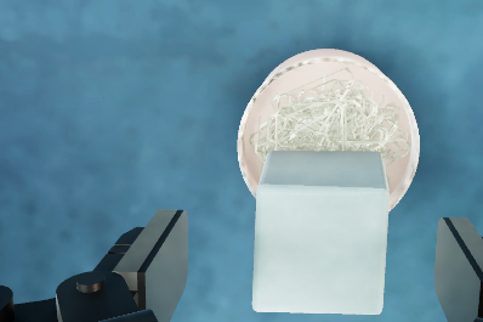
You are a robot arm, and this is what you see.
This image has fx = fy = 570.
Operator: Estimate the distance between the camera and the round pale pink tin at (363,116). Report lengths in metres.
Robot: 0.184
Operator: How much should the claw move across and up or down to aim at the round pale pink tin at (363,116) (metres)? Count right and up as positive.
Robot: (0.017, 0.028)
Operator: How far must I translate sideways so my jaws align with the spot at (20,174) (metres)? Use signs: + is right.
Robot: -0.117
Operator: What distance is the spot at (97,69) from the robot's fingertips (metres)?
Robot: 0.118
